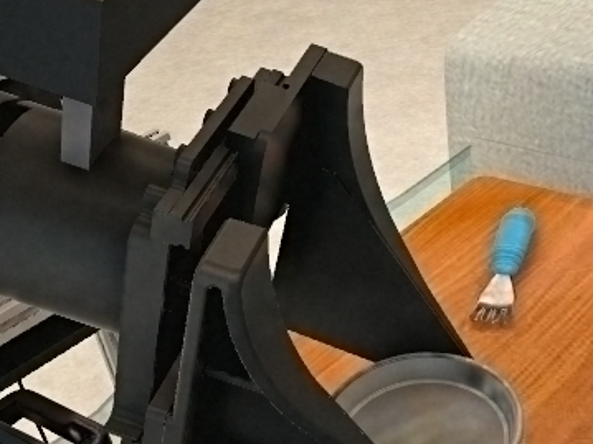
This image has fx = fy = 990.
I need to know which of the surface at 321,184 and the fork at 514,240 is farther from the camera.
The fork at 514,240.
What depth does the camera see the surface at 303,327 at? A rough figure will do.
About 35 centimeters.
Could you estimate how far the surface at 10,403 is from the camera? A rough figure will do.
About 57 centimeters.
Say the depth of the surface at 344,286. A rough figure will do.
About 33 centimeters.
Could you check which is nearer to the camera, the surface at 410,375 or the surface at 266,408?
The surface at 266,408.
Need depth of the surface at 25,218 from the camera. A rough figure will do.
About 28 centimeters.
